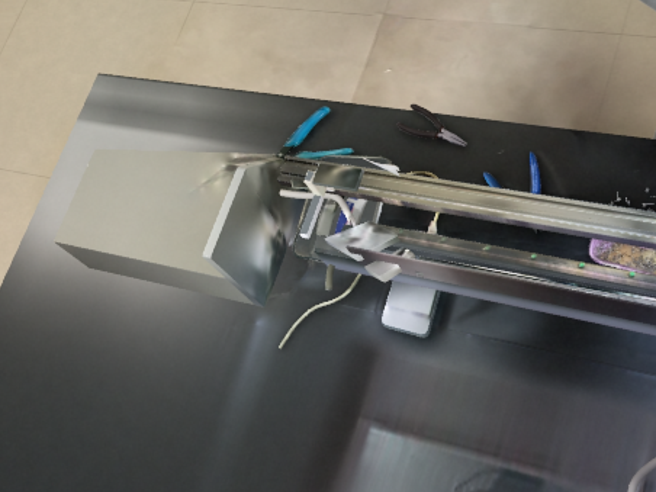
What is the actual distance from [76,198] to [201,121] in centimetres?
25.8

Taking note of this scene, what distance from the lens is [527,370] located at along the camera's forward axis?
4.699 feet

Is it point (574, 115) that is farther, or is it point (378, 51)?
point (378, 51)

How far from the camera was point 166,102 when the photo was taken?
1.861m

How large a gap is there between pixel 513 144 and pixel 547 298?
1.099ft

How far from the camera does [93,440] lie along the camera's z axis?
1.626 metres

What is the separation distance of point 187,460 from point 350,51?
5.234 feet

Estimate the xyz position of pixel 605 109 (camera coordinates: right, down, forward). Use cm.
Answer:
(66.2, -32.5, 254.1)

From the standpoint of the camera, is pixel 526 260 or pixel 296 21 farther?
pixel 296 21

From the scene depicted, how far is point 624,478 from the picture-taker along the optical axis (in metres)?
1.331

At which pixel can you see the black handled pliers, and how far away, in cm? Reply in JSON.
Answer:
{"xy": [434, 135], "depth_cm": 162.4}

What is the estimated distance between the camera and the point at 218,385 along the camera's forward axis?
158.9cm

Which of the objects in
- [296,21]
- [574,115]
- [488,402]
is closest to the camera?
[488,402]

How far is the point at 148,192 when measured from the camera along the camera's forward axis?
1.649 m

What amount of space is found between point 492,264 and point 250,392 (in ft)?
1.394

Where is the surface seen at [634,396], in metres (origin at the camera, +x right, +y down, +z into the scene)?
(0.393, 0.193, 1.368)

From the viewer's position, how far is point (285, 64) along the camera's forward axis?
2947mm

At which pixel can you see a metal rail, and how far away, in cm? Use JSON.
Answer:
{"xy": [427, 241], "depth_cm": 140.0}

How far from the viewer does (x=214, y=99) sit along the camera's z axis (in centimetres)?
182.6
